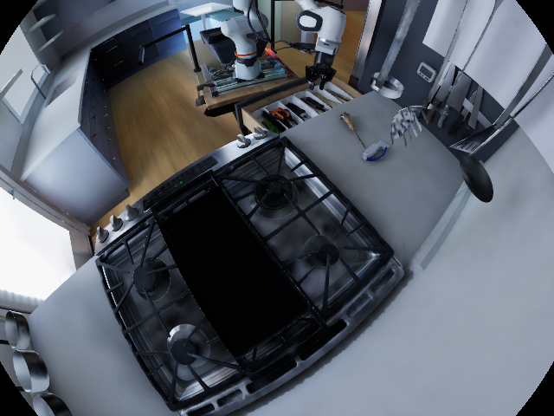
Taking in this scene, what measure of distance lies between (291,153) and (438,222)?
584 mm

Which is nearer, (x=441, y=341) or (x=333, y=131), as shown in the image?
(x=441, y=341)

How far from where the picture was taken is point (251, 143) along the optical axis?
731mm

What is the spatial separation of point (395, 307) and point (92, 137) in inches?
74.90

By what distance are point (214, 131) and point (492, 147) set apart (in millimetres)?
2140

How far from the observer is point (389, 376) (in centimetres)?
21.1

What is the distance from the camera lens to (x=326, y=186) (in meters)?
0.669

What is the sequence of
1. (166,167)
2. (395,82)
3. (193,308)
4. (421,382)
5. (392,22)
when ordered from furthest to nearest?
(166,167), (392,22), (193,308), (395,82), (421,382)

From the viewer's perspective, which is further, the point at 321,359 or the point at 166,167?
the point at 166,167

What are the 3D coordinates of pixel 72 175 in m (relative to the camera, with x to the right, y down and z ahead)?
(-1.509, -0.239, 1.091)

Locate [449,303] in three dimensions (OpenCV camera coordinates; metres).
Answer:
(0.277, 0.154, 0.249)

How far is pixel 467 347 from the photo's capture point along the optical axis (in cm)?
14.1

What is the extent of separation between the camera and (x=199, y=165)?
71.6 centimetres

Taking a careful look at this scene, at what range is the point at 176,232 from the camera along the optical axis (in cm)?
54.0

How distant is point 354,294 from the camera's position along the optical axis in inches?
20.30

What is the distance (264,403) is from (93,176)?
1.787 metres

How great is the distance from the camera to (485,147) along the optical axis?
0.605 meters
